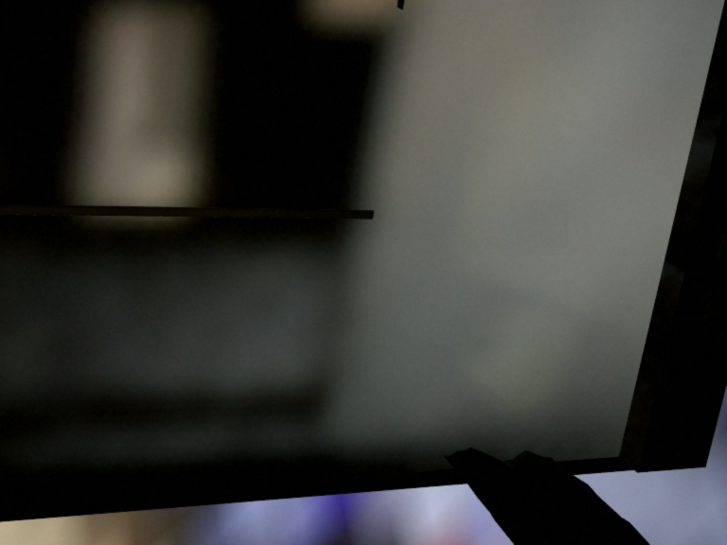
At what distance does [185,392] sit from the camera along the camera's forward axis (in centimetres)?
340.3

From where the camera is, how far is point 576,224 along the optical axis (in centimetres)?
370.0

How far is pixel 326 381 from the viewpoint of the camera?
3.560 metres

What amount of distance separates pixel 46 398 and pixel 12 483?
0.235 meters

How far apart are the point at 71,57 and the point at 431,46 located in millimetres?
880

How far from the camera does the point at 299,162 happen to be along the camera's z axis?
3.302 meters

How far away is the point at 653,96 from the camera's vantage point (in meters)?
3.651

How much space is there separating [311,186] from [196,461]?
0.771 m

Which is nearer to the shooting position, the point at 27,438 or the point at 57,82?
the point at 57,82

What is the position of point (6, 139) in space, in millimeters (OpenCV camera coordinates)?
(-787, -293, 2997)

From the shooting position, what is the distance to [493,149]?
11.516ft

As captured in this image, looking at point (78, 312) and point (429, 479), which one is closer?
point (78, 312)

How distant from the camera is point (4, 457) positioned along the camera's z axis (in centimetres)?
327.0

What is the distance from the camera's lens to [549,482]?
12.511 ft

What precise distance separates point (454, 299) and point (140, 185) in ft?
3.065

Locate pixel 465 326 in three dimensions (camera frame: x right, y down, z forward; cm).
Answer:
(27.5, 14.7, 367.5)

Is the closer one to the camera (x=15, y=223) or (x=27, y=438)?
(x=15, y=223)

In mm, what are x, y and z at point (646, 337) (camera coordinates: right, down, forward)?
(819, 188, 3945)

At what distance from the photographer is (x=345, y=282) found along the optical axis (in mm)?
3476

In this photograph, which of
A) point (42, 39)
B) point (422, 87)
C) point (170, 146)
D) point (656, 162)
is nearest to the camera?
point (42, 39)

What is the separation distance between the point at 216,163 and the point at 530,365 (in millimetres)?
1136

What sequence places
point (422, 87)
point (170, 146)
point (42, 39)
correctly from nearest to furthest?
point (42, 39) → point (170, 146) → point (422, 87)

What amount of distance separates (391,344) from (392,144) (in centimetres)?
55.4
